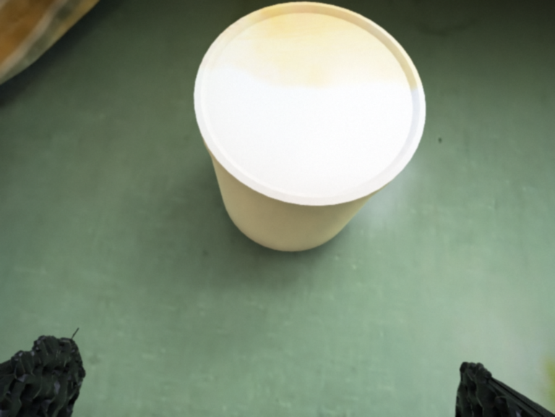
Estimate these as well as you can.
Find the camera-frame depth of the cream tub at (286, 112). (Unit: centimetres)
13.6 centimetres.

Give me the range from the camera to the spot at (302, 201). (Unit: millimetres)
125 millimetres.

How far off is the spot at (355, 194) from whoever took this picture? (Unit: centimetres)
12.7 centimetres.

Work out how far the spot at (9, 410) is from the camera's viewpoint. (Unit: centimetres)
6.8 centimetres.

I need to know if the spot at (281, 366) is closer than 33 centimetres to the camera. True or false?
True.

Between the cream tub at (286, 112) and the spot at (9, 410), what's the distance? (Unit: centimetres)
11.1 centimetres.

